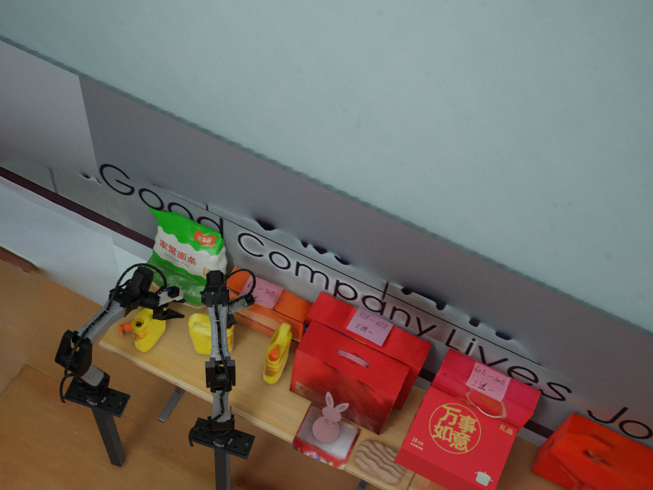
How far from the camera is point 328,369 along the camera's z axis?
277.9 cm

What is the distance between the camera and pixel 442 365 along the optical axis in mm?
2768

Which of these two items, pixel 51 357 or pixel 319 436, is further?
pixel 51 357

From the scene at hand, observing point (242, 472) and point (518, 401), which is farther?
point (242, 472)

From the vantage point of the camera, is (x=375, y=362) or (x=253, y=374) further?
(x=253, y=374)

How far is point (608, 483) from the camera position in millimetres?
2802

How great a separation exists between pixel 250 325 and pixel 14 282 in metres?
1.41

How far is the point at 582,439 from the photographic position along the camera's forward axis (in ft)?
8.89

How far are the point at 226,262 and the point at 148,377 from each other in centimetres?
106.6

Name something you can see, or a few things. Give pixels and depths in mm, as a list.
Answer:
- wavy tan slab [367, 456]: 2942 mm
- red gift box [447, 377]: 2775 mm

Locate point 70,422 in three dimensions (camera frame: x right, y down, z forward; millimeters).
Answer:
(-1085, 750, 3643)

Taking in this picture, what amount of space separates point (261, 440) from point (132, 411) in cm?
56.9

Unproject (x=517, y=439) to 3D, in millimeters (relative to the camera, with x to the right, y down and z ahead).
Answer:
(679, 691, 3055)

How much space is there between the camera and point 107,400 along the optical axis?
2.97 metres

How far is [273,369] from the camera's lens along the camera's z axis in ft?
9.71

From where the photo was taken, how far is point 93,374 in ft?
9.14

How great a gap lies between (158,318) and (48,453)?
1086 millimetres

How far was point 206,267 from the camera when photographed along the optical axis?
115.74 inches
